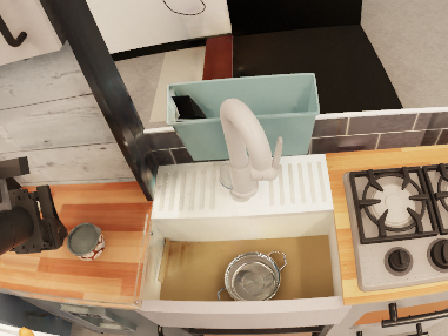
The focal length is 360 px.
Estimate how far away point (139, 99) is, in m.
1.646
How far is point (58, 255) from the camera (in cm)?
61.0
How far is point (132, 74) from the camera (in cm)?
178.0
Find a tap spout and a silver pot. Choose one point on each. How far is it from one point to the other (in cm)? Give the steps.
Tap spout: at (238, 134), depth: about 48.9 cm
Silver pot: at (262, 269), depth: about 63.0 cm
Difference in the image plane: about 24.7 cm
Depth difference = 63.0 - 48.9 = 14.1 cm
Straight-line distance = sqrt(difference in the image plane^2 + depth difference^2) = sqrt(24.7^2 + 14.1^2) = 28.4 cm
